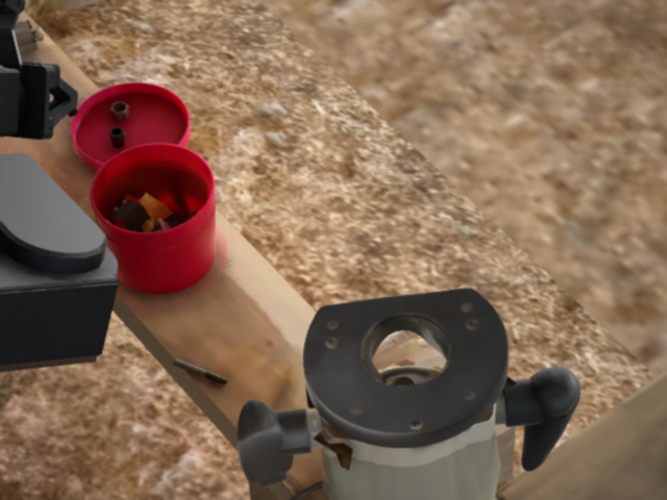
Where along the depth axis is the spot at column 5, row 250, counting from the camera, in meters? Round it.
1.5
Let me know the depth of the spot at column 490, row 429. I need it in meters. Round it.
1.6
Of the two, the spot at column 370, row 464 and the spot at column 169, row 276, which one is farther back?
spot at column 169, row 276
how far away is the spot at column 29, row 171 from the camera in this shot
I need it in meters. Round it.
1.6
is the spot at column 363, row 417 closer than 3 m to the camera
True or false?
True
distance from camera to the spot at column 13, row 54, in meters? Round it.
1.8
